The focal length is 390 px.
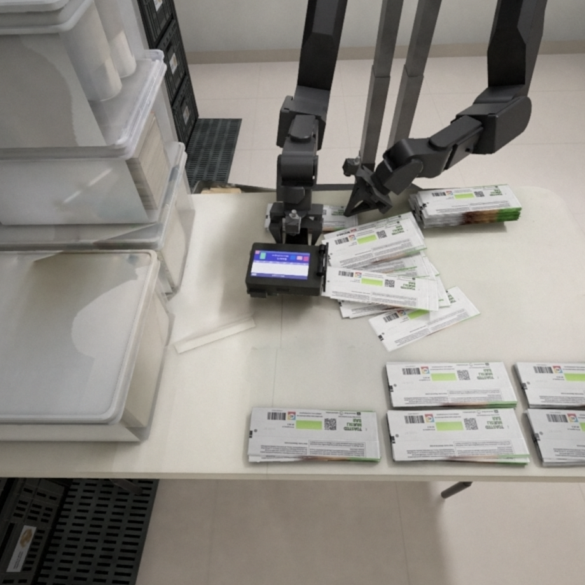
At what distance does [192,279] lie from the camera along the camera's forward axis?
0.85 meters

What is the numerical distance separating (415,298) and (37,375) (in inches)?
25.78

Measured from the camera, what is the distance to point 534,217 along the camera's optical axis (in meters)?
0.94

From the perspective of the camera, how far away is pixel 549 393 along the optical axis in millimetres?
673

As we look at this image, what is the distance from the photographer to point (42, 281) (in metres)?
0.63

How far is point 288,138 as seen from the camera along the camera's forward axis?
76.7cm

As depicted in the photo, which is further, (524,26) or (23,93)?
(524,26)

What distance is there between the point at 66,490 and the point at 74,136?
4.138 feet

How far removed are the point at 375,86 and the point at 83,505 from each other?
1611 millimetres

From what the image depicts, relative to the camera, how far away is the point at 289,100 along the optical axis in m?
0.92

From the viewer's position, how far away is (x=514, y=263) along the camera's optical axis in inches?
33.91

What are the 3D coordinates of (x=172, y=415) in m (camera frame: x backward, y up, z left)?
(-0.671, -0.215, 0.210)

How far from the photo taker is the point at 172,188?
0.76 metres

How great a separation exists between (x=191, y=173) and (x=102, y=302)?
1851 millimetres

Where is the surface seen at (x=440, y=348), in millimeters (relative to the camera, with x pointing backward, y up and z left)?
(-741, -107, -278)

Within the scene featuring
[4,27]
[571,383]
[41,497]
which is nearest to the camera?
[4,27]

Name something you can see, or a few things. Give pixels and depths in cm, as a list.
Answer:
- white flat packet (573, 380): 68.6 cm
- black handheld inkjet printer (287, 275): 73.6 cm

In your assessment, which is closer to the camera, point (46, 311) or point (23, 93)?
point (23, 93)
